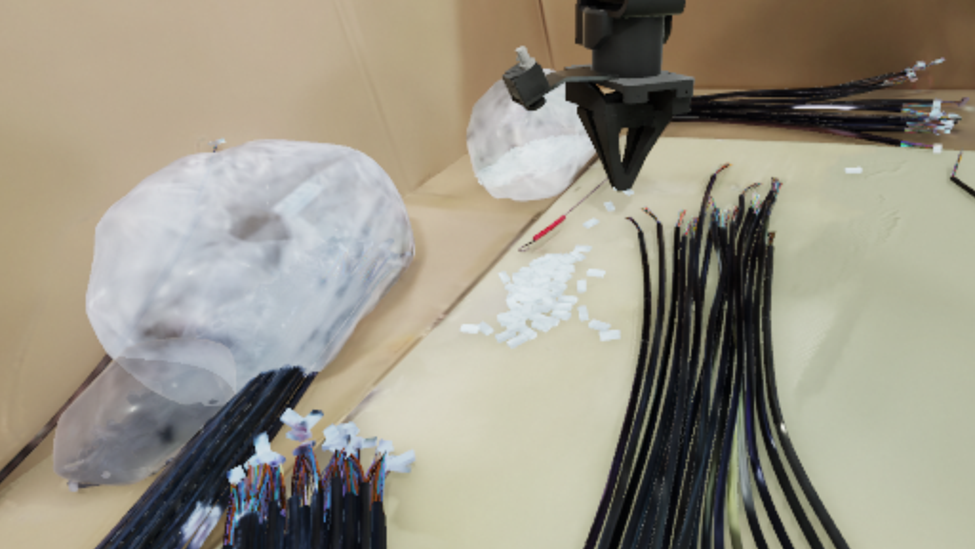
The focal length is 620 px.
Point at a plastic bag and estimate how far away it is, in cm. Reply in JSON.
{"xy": [219, 250], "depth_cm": 38.5}
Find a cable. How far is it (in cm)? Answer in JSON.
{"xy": [831, 528], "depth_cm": 28.4}
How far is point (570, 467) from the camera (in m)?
0.34
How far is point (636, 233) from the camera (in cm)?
55.0
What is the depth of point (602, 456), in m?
0.34
